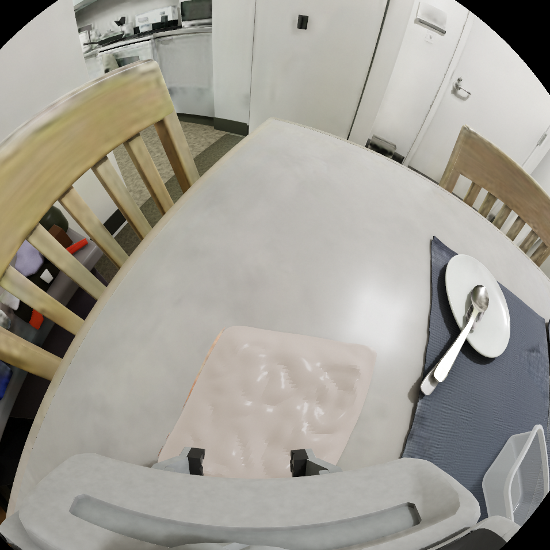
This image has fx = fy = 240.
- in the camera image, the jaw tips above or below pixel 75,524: Above.
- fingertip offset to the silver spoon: 0.175 m right, 0.050 m up and 0.018 m forward.
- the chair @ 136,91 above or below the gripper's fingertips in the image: Above.
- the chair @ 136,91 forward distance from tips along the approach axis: 0.023 m.
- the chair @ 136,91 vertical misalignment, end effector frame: 0.392 m up.
